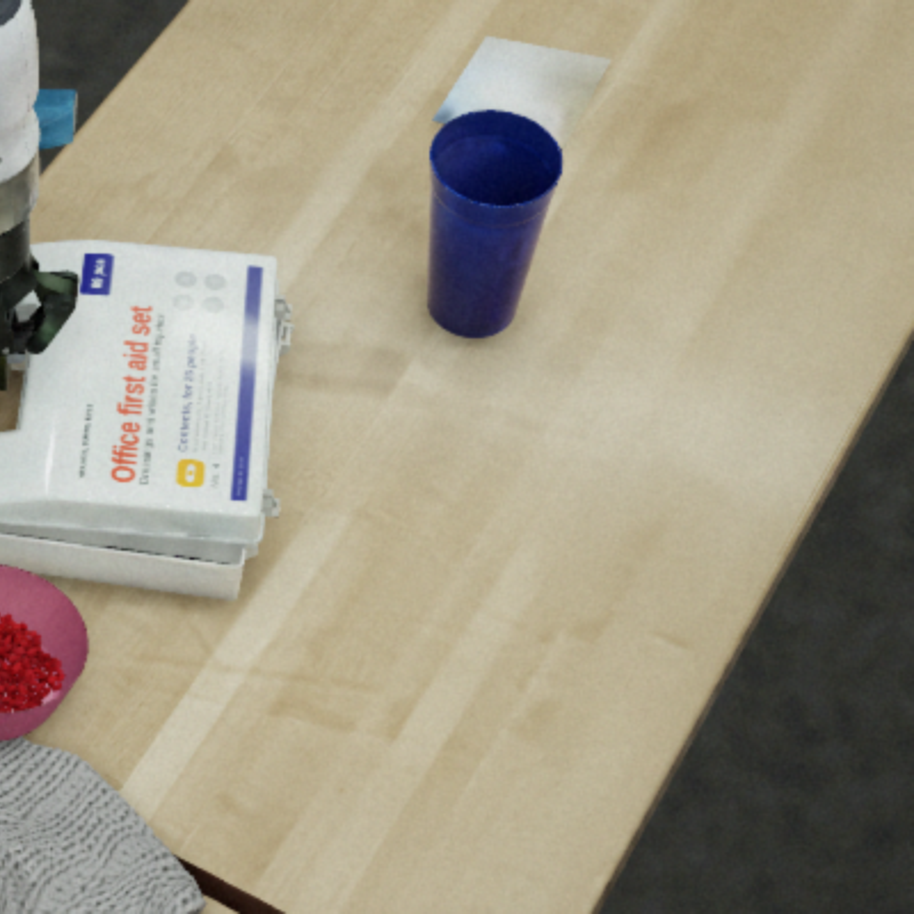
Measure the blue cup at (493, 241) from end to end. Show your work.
Actual size: about 16.2 cm
Endpoints: (491, 335), (497, 109)
Size in pixels = sqrt((497 - 491)^2 + (335 - 109)^2) = 226 px
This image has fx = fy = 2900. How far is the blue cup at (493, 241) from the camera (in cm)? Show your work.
Depth = focal length * actual size / size in pixels = 2900 * 16.2 / 226 = 207.9 cm
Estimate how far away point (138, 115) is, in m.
2.147
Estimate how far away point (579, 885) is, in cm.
176.3
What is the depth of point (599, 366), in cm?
201.3
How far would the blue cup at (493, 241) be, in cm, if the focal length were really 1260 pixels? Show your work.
Depth = focal length * actual size / size in pixels = 1260 * 16.2 / 226 = 90.3 cm
